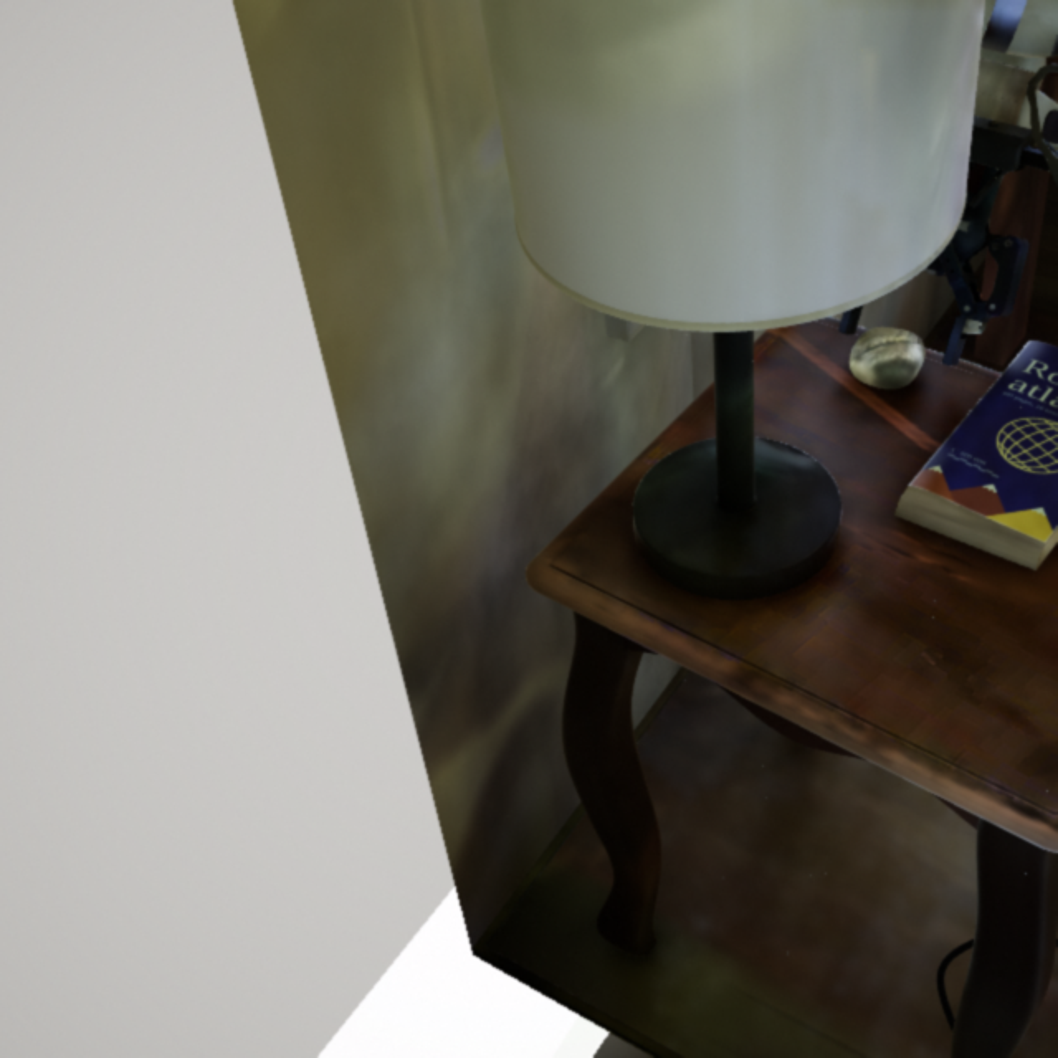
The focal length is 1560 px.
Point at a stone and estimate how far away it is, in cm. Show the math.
Location: (876, 361)
Edges: (849, 357), (924, 357)
Apparent span = 924 − 849 = 75 px
Real span ≈ 5.6 cm
Depth = focal length × real span ÷ apparent span = 1560 × 5.6 ÷ 75 = 116.5 cm
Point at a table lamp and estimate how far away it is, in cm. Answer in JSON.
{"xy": [619, 200], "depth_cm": 80.7}
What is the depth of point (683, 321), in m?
0.847
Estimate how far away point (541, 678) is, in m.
1.405
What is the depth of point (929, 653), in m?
1.020
